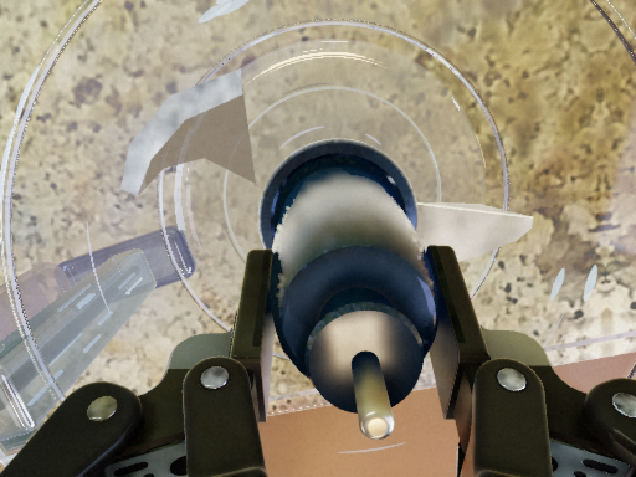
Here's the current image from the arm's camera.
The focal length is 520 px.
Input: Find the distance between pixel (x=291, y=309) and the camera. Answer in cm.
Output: 10.4 cm
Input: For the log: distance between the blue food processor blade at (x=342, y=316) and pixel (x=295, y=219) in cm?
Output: 5.1 cm
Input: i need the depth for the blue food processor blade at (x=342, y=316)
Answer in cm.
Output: 8.6 cm
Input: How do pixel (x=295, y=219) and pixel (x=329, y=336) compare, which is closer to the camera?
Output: pixel (x=329, y=336)
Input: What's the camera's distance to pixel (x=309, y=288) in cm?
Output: 10.3 cm
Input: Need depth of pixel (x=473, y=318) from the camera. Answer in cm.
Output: 10.8 cm
